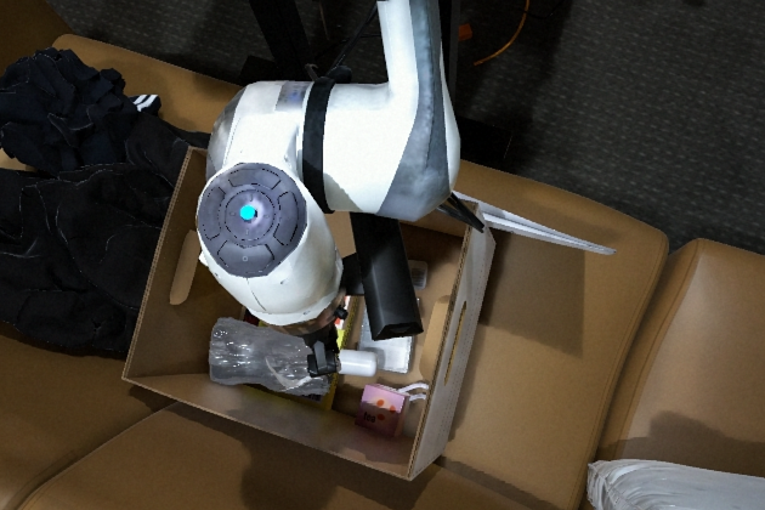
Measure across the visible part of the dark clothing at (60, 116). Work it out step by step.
Actual size ≈ 17.4 cm
Endpoints: (38, 168), (84, 63)
Size in pixels = sqrt((84 - 38)^2 + (168 - 63)^2) = 115 px
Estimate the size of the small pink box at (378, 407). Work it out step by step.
Actual size ≈ 7.2 cm
Endpoints: (360, 402), (406, 416)
Size in pixels = sqrt((406 - 360)^2 + (416 - 402)^2) = 48 px
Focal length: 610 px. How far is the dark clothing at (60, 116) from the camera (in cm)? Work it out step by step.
Depth = focal length * actual size / size in pixels = 610 * 17.4 / 115 = 92.3 cm
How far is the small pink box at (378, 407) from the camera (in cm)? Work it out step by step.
Depth = focal length * actual size / size in pixels = 610 * 7.2 / 48 = 91.5 cm
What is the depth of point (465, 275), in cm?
69.6
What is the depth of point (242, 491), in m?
0.661
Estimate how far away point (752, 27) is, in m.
1.519
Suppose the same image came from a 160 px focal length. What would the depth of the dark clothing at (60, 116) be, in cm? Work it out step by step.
Depth = focal length * actual size / size in pixels = 160 * 17.4 / 115 = 24.2 cm
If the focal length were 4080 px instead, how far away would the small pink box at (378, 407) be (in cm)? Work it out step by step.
Depth = focal length * actual size / size in pixels = 4080 * 7.2 / 48 = 612.0 cm
